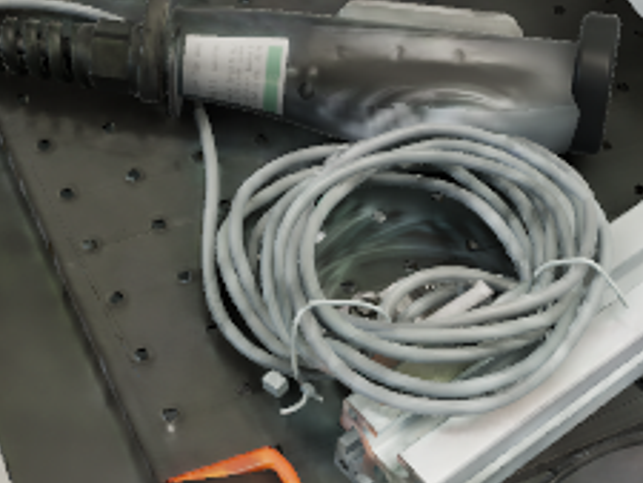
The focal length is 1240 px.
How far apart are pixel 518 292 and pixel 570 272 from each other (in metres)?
0.022

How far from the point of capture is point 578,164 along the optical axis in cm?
48.1

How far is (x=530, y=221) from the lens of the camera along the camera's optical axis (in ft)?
1.355

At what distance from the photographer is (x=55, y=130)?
1.545 feet

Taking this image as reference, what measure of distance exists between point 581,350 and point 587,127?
109 mm

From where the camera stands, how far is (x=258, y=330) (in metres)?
0.396

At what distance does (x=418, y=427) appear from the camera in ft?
1.208

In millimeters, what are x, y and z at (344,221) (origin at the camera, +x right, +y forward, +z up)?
(9, 453, 7)

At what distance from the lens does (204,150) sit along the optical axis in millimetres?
462

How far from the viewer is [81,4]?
1.693ft

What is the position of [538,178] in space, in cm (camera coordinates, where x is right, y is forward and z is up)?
(7.4, 42.2, 2.1)

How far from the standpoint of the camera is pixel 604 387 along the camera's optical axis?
15.63 inches
